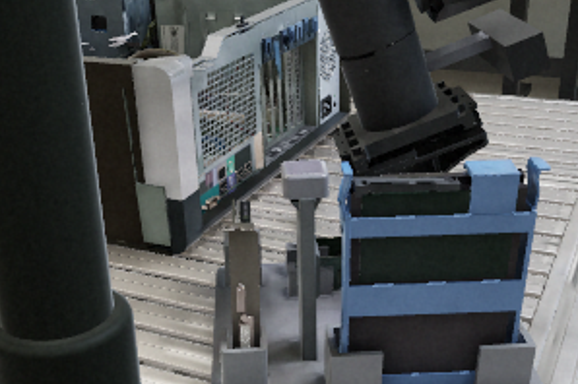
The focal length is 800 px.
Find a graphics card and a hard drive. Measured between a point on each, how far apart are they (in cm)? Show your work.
Graphics card: at (245, 295), depth ≈ 50.7 cm
Hard drive: at (443, 231), depth ≈ 46.1 cm
Gap in the image plane ≈ 12.2 cm
Depth gap = 50.7 − 46.1 = 4.6 cm
Total distance = √(gap in the image plane² + depth gap²) = √(12.2² + 4.6²) = 13.0 cm
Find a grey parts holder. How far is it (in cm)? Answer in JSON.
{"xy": [291, 381], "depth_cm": 54.2}
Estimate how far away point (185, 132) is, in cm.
68.3
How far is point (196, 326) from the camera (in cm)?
62.1
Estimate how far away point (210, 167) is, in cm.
76.6
